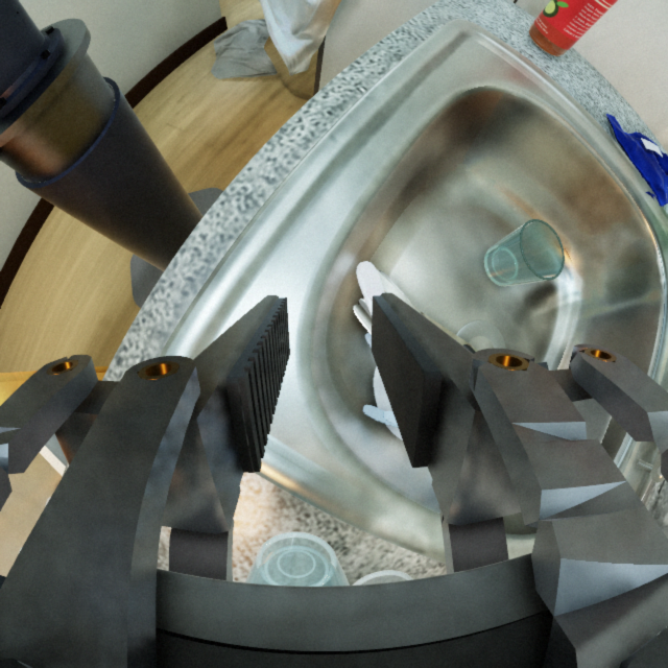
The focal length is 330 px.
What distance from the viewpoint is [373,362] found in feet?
1.230

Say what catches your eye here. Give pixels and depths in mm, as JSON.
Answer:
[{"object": "white utensil", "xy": [363, 270], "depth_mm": 346}, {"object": "blue cloth", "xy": [654, 163], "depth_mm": 256}]

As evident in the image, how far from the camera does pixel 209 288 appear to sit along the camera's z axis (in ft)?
0.636

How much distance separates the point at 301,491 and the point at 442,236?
34.2 centimetres

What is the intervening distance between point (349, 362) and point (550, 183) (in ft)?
1.177

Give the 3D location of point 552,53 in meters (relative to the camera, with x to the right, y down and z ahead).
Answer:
(0.293, -0.376, 0.252)

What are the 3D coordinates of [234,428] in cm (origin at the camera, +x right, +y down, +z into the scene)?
(-1.7, 1.6, 5.3)

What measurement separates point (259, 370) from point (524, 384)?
0.048 m

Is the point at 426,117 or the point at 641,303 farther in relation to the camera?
the point at 641,303

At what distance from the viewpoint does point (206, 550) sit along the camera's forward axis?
0.131 feet

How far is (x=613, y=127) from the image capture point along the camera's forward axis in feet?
0.848

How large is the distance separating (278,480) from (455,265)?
1.092ft

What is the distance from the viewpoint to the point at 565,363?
38.9 cm

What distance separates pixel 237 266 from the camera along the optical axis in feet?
0.644

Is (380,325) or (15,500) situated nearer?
(380,325)

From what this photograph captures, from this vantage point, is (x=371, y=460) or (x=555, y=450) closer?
(x=555, y=450)

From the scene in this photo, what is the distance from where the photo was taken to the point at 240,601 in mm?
16

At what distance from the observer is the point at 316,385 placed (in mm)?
212
